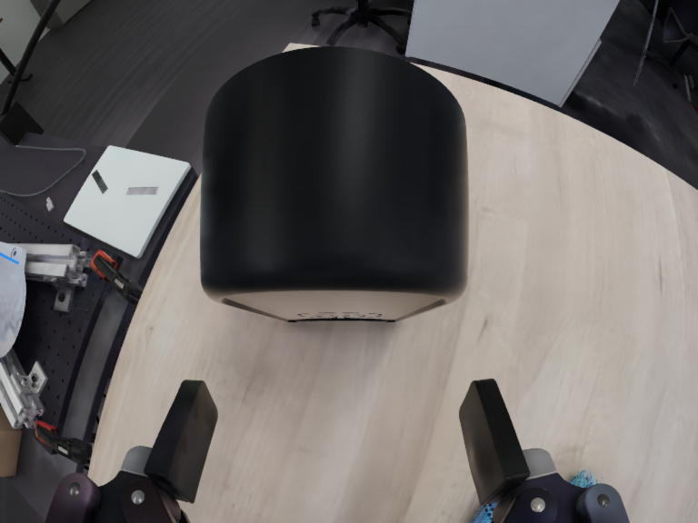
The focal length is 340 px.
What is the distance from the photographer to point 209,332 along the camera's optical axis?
219mm

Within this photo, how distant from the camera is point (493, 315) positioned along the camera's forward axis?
222mm

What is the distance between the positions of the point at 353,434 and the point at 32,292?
516 millimetres

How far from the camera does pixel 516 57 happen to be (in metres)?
1.211

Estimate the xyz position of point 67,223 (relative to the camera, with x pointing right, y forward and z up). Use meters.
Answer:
(-0.448, 0.402, 0.060)

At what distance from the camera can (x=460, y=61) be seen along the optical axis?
135.5 cm

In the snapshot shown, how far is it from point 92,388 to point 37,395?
10.7 centimetres

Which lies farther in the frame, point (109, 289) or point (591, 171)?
point (109, 289)

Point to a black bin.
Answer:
[292, 171]

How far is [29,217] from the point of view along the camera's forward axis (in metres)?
0.398

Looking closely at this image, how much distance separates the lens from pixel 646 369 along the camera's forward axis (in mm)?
201

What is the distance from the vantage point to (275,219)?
0.069 m

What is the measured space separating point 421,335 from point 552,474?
5.96 inches

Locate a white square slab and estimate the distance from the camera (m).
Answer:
[120,190], 0.410 m

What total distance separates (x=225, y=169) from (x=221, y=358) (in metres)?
0.172

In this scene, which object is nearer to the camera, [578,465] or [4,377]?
[578,465]

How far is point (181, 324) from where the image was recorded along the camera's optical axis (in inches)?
8.68

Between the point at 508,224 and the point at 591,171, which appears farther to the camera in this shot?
the point at 591,171

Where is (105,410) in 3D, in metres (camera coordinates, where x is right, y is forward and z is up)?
(-0.189, 0.195, -0.116)
